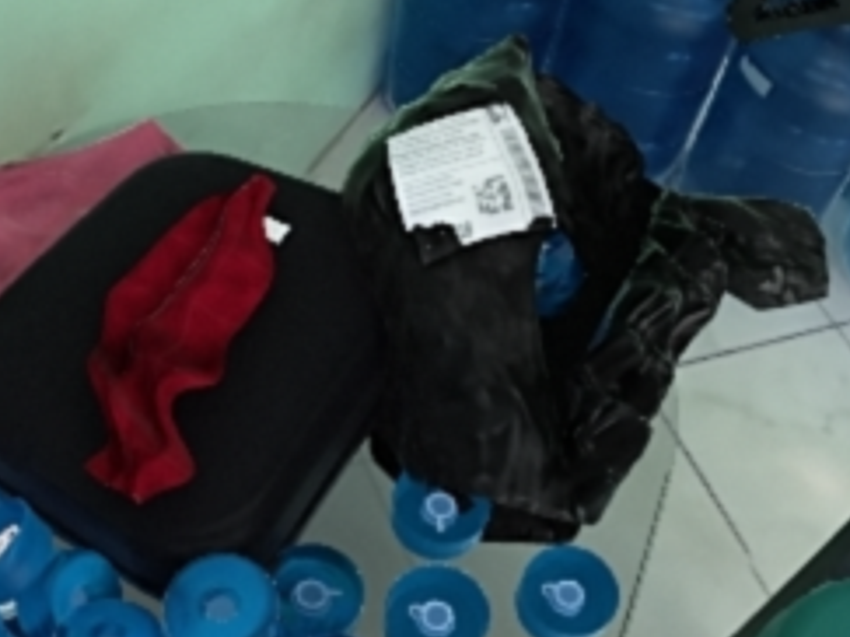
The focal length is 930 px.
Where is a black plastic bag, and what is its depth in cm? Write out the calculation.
Position in the image: (491, 138)
Edge pixels: (381, 123), (661, 406)
Size in pixels = √((661 - 381)² + (406 - 123)²) = 398 px
Real size ≈ 24.8 cm
Depth = focal length × real size / size in pixels = 930 × 24.8 / 398 = 57.9 cm
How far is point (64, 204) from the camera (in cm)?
62.7
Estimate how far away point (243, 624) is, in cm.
41.4
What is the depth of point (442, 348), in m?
0.500
